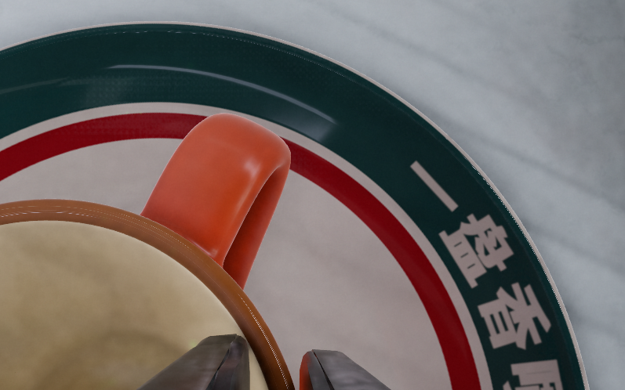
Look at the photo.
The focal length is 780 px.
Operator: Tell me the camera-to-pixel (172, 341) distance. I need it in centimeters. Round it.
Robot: ~13 centimeters.
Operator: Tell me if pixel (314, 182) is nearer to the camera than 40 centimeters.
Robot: Yep.
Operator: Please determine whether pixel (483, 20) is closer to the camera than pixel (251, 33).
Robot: Nope.
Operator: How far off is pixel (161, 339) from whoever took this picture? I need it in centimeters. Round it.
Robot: ~13 centimeters.
